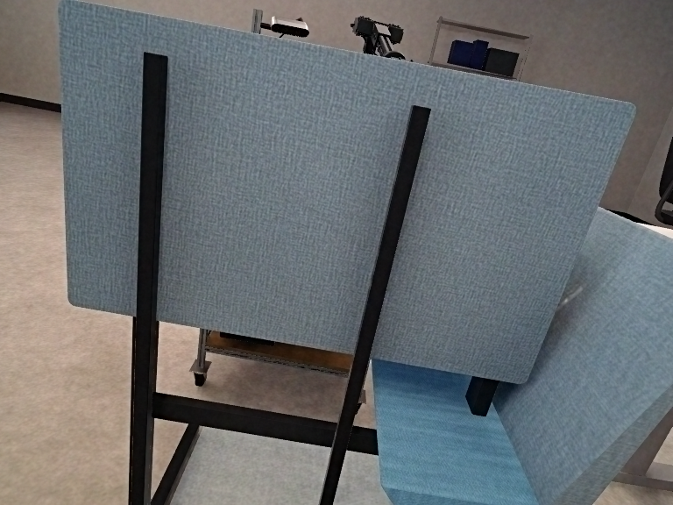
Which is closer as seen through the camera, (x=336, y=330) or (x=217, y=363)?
(x=336, y=330)

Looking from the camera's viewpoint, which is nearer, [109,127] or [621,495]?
[109,127]

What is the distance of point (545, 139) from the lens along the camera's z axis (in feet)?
1.719

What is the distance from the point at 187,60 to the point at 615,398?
0.636 meters

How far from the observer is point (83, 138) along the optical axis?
53.9 cm

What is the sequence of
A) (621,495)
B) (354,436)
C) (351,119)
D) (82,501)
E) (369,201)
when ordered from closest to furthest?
(351,119), (369,201), (354,436), (82,501), (621,495)

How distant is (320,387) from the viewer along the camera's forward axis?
141.5cm

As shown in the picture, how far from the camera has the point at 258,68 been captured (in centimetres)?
50.6

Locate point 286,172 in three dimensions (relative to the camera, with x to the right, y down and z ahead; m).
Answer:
(-0.062, -0.100, 0.546)

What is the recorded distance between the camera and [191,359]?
1.423m

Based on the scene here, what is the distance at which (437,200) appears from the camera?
553 millimetres

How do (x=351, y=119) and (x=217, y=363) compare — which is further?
(x=217, y=363)

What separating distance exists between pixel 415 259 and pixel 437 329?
4.41 inches

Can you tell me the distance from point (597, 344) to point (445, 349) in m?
0.194

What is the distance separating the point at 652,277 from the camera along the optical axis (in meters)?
0.546

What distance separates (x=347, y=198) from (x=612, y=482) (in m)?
1.279

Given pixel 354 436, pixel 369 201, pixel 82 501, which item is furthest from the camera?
pixel 82 501

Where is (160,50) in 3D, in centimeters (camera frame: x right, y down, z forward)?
(-20.1, -23.1, 50.2)

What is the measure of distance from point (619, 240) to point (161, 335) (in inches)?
54.37

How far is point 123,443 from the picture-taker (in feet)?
3.535

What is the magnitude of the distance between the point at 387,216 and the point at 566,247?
24.1 cm

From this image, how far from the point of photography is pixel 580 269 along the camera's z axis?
0.663 metres

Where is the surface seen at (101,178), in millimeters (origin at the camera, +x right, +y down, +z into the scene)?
(-299, -94, 556)
